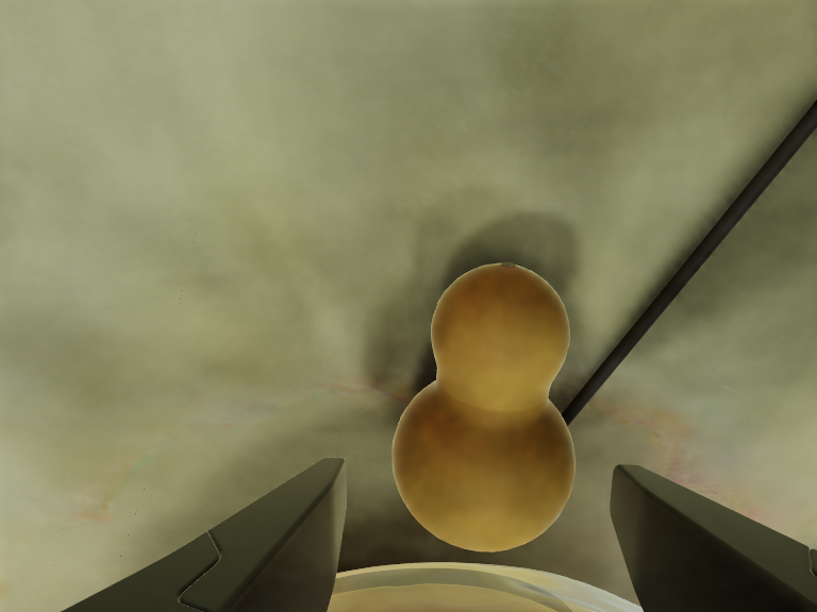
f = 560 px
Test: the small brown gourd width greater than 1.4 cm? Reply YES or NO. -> YES
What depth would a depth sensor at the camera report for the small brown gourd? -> 9.4 cm
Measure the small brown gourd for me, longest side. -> 4.9 cm
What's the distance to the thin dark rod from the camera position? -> 9.3 cm
